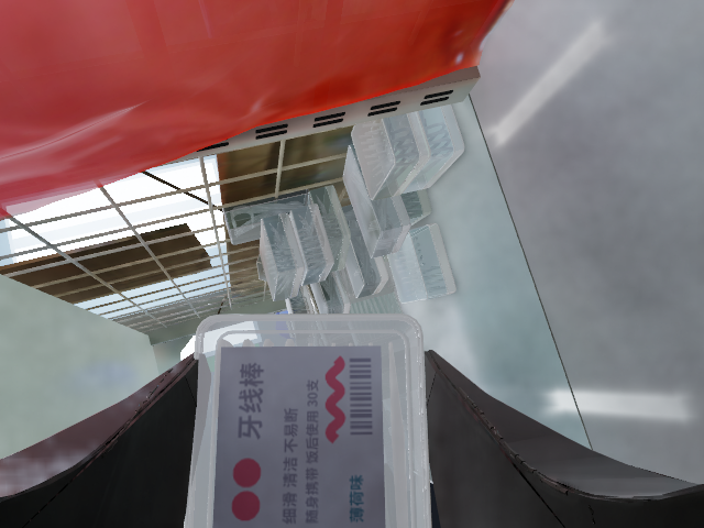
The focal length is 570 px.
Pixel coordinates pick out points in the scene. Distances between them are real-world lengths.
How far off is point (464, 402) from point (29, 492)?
0.234 ft

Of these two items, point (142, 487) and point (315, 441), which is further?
point (315, 441)

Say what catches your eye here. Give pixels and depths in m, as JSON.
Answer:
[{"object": "floss pick box", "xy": [322, 257], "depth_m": 0.487}]

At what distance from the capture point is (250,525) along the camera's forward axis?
12.8 cm

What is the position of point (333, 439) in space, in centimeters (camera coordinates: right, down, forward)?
(-0.4, 4.1, 13.3)

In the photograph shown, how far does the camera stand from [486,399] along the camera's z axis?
106mm

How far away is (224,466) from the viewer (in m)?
0.131

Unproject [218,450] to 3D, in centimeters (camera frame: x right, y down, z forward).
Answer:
(-3.1, 4.3, 13.2)

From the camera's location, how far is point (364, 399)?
0.136 m

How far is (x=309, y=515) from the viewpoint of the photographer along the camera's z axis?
129 mm

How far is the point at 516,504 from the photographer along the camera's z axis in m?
0.079

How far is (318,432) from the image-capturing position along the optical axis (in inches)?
5.27

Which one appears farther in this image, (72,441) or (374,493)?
(374,493)

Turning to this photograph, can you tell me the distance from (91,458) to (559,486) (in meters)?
0.064

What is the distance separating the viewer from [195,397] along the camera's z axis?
0.437ft

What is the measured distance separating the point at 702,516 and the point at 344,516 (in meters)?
0.100

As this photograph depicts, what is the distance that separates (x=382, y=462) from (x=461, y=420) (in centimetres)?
3.4

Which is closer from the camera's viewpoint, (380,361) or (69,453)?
(69,453)
